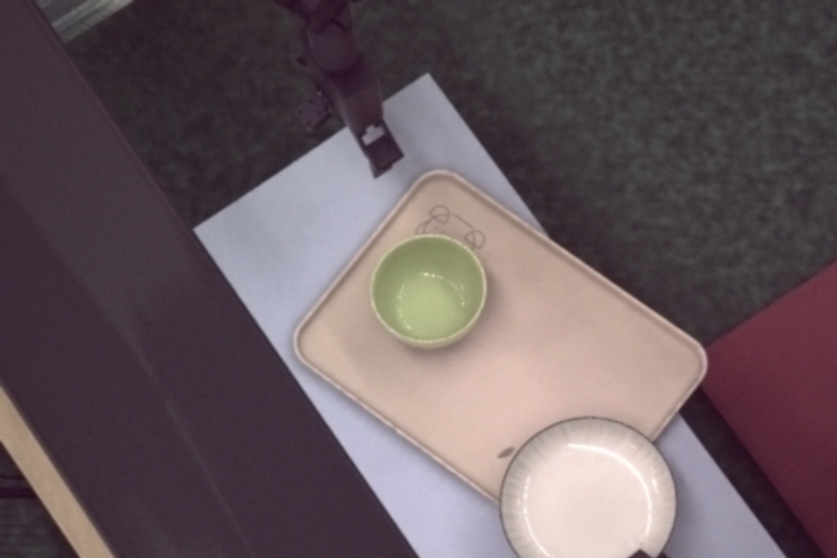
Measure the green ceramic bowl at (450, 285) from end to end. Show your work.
Real size ≈ 12.1 cm
Opposite edges: (389, 330), (470, 249)
Size in the image = √((470 - 389)² + (330 - 249)²) = 115 px
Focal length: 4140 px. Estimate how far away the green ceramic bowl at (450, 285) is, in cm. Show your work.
Depth = focal length · real size / size in the image = 4140 · 12.1 / 115 = 435.6 cm
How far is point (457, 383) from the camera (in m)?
4.37
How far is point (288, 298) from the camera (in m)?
4.41
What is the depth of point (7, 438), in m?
4.39
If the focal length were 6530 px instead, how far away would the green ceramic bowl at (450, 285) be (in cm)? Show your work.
Depth = focal length · real size / size in the image = 6530 · 12.1 / 115 = 687.1 cm
